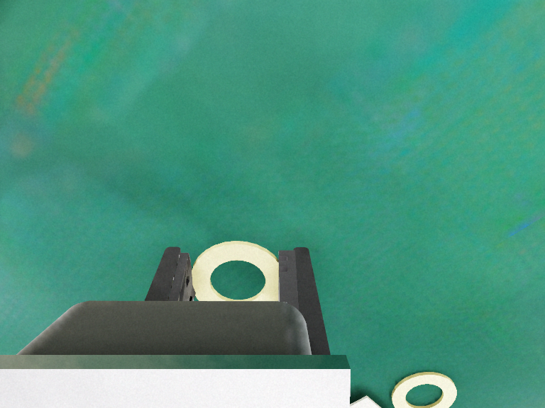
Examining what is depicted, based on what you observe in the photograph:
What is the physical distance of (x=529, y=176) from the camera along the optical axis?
14.1cm

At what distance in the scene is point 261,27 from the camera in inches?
4.74

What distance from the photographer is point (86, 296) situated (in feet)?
0.533

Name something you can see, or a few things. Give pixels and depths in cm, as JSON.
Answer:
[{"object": "pale yellow ring", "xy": [257, 252], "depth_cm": 12.0}]

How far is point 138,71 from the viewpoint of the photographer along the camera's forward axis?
0.125 metres

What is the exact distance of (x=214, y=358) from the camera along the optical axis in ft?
0.107

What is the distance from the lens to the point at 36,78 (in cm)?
12.6

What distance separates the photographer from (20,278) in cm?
15.8

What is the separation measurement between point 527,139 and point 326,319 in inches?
3.25

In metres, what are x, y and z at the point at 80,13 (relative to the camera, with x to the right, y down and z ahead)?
(-0.045, -0.045, 0.119)

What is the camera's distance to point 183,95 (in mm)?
129

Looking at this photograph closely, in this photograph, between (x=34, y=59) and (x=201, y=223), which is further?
(x=201, y=223)

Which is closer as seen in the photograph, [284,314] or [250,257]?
[284,314]

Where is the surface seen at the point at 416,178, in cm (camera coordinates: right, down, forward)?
(4.1, -0.7, 14.1)

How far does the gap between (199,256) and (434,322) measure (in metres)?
0.091

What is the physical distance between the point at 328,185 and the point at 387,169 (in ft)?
0.056

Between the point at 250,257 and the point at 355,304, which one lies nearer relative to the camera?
the point at 250,257

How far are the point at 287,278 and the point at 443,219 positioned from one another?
6.0 cm
